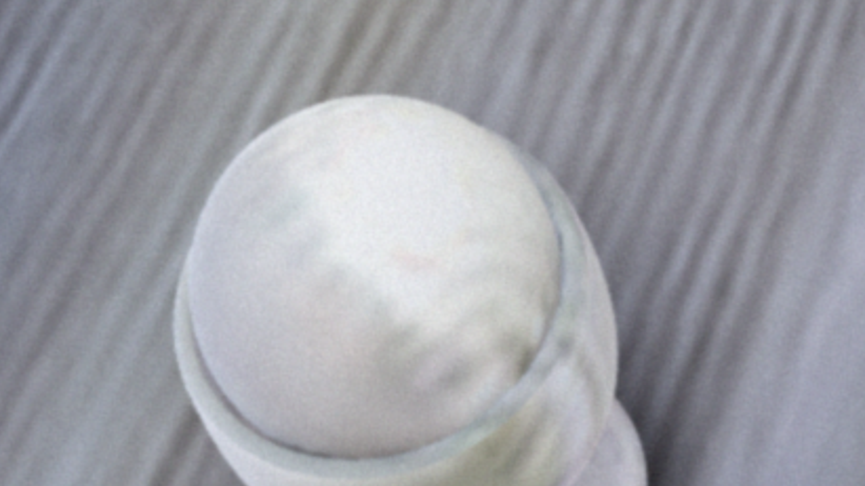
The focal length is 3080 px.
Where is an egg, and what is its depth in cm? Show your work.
Position in the image: (331, 276)
Opposite edges: (238, 409), (502, 145)
Size in pixels = sqrt((502 - 238)**2 + (409 - 145)**2) = 373 px
Actual size ~ 4.1 cm
Distance = focal length * actual size / size in pixels = 3080 * 4.1 / 373 = 33.9 cm
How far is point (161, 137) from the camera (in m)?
0.438
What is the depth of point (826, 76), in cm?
41.4
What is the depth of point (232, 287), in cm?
33.3
